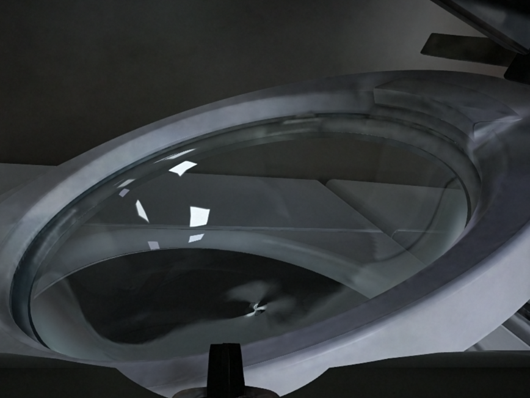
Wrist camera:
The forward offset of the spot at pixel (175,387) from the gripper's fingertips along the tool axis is 1 in.
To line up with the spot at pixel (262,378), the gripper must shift right.
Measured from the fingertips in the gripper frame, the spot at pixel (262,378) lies 1 in to the right, 1 in down and 1 in forward.
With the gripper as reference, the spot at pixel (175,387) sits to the left.
